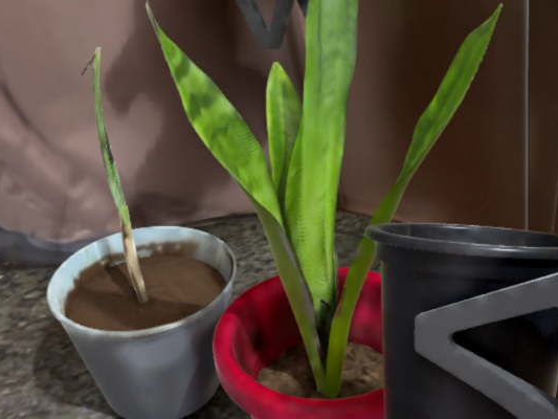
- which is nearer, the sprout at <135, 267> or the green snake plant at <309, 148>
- Going with the green snake plant.
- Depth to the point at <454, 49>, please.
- Around 697 millimeters.
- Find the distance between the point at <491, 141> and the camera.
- Close to 724 millimeters.
